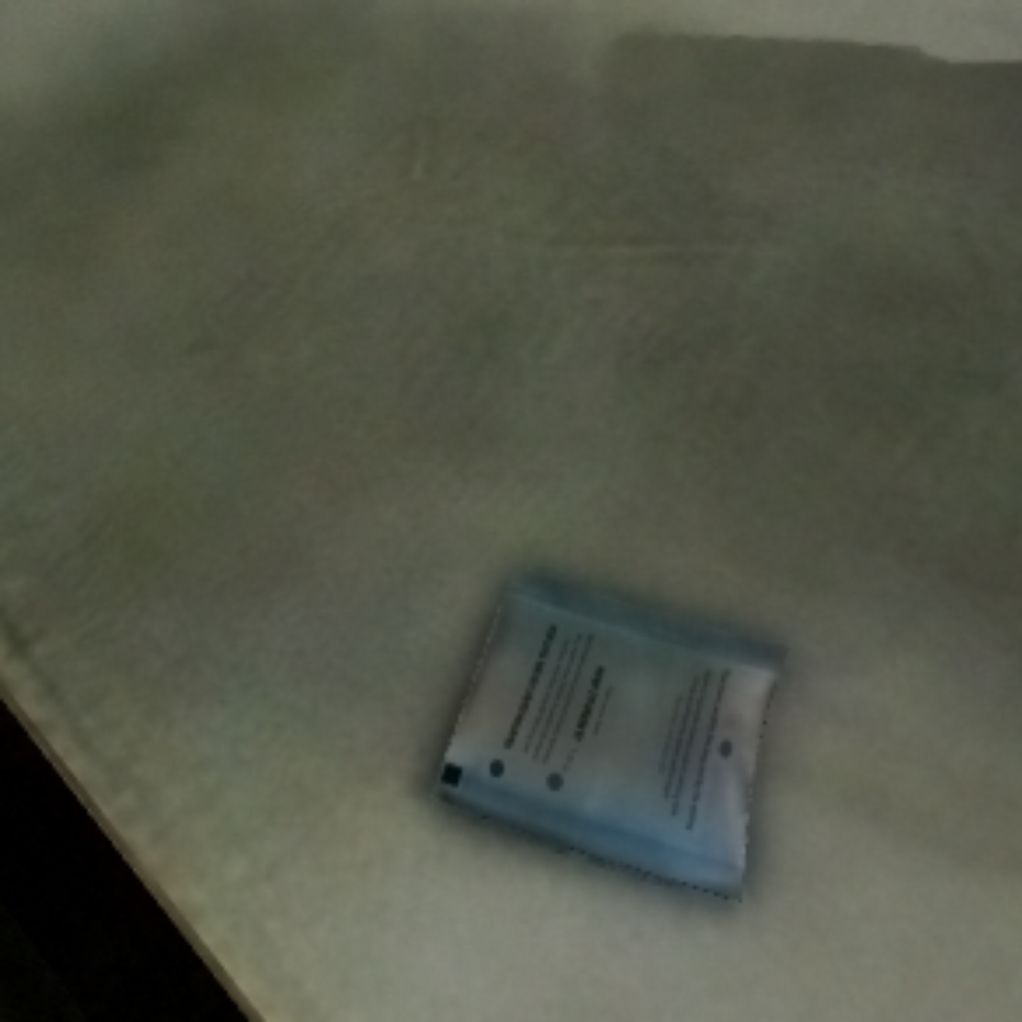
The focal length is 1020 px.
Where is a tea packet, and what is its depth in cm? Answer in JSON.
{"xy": [565, 694], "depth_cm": 26.3}
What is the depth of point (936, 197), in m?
0.358
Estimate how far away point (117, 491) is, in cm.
33.6
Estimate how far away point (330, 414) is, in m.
0.342
